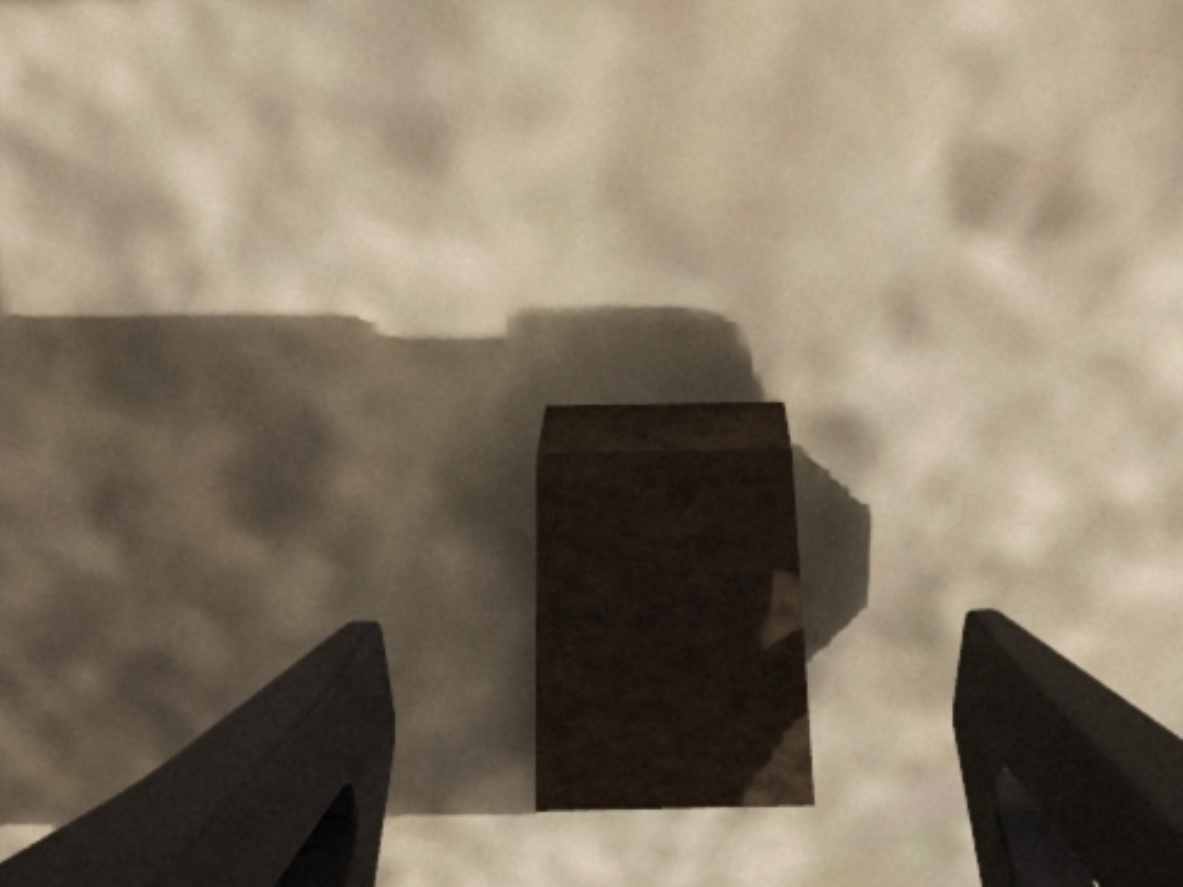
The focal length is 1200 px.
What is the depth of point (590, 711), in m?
0.134
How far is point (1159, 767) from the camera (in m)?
0.078
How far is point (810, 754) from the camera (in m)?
0.140
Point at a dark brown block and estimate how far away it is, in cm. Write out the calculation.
Pixel: (677, 665)
Endpoints: (535, 608), (801, 603)
Size in the image = sqrt((801 - 535)**2 + (608 - 603)**2) = 266 px
Actual size ~ 2.8 cm
Depth = focal length * actual size / size in the image = 1200 * 2.8 / 266 = 12.6 cm
